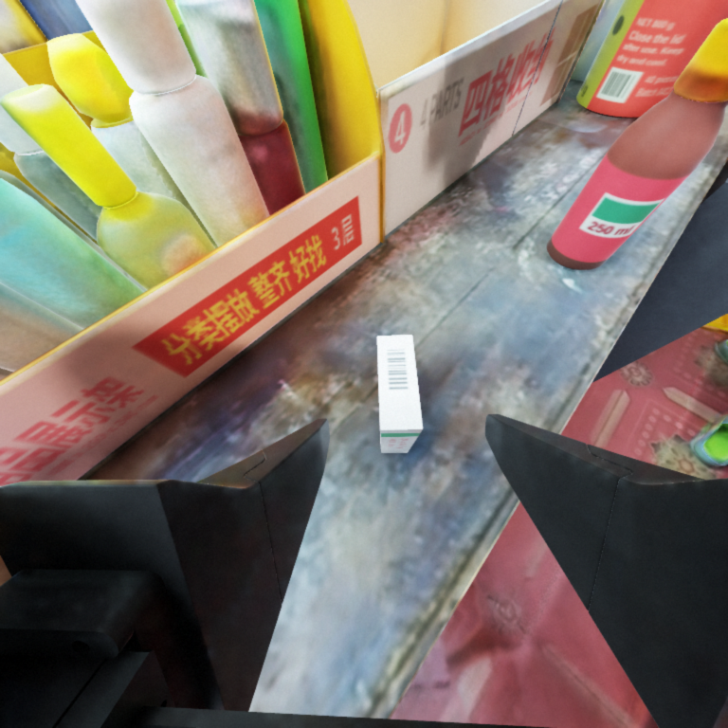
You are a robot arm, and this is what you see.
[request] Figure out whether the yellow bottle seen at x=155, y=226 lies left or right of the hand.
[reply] left
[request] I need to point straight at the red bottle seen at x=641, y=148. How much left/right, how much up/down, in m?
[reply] 0.169 to the right, then 0.156 up
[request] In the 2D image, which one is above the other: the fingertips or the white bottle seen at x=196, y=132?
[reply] the white bottle seen at x=196, y=132
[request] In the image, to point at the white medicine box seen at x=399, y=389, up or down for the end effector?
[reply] up
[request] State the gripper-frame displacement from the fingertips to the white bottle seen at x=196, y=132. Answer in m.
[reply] 0.113 to the left, then 0.142 up, then 0.061 forward
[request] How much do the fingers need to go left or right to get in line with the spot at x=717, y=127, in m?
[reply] 0.202 to the right
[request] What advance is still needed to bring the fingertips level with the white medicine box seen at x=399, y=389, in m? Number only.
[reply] 0.020
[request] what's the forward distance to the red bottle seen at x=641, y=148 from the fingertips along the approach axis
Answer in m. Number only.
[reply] 0.117
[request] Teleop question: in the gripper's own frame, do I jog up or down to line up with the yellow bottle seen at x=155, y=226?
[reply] up
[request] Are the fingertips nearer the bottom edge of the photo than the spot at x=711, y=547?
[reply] no
